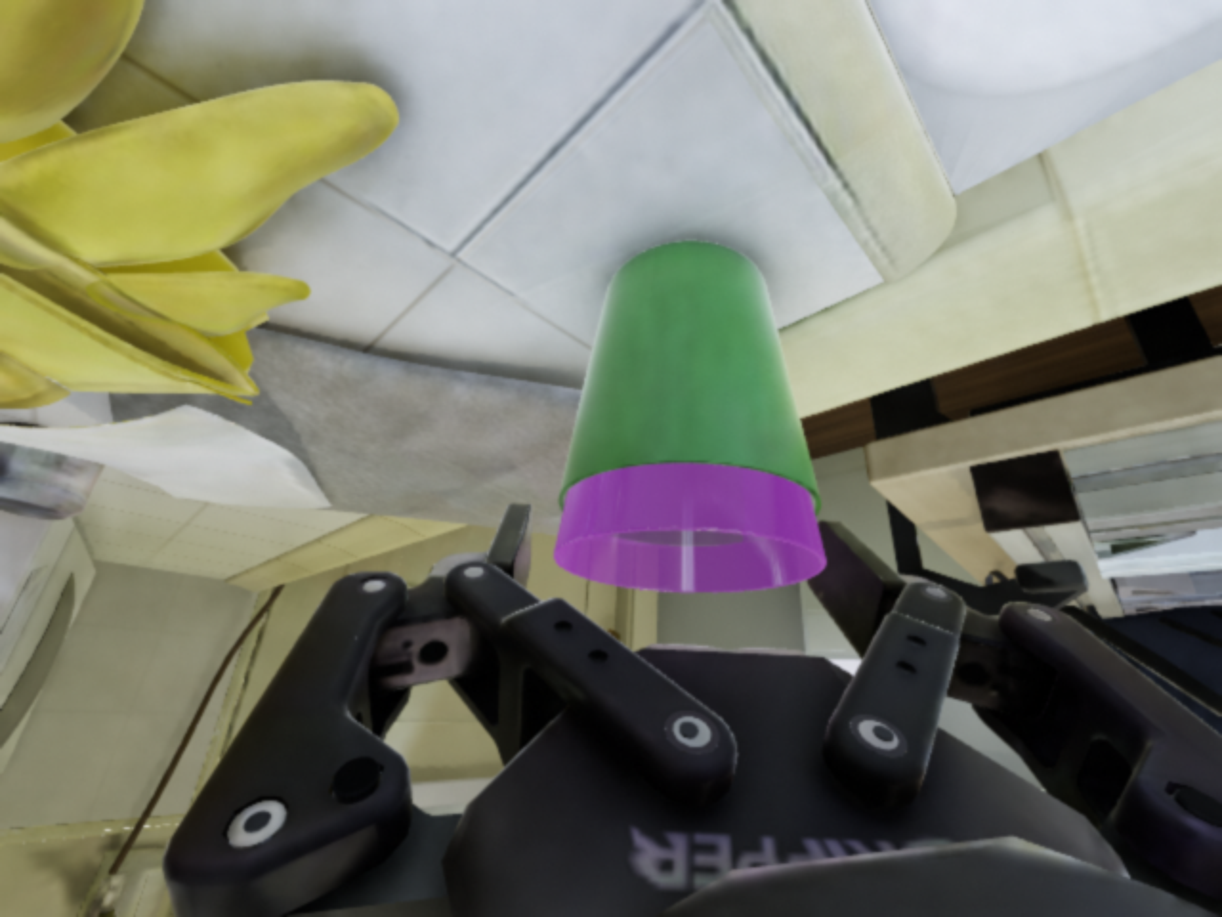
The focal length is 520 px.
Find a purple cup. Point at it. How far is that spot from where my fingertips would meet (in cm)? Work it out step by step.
Where the fingertips would meet: pixel (668, 524), depth ≈ 17.0 cm
Purple cup: pixel (720, 516), depth ≈ 11.9 cm
Ahead = object depth - fingertip depth = 11.9 - 17.0 = -5.1 cm
Right of the fingertips ≈ 0.6 cm
Down from the fingertips ≈ -0.8 cm
Straight-line distance = sqrt(ahead^2 + right^2 + down^2) = sqrt((-5.1)^2 + 0.6^2 + (-0.8)^2) = 5.2 cm
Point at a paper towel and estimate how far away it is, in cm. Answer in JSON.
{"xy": [189, 463], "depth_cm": 27.3}
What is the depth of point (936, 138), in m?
0.15
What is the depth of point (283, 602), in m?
0.92
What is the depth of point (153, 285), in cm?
14.0
